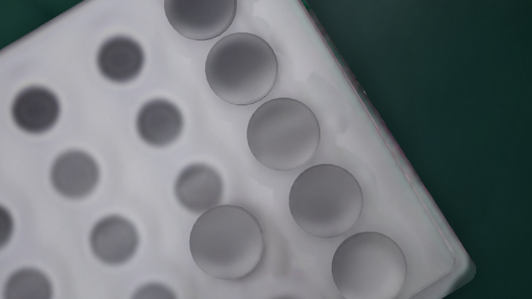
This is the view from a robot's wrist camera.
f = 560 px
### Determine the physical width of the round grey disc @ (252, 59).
2.0 cm.

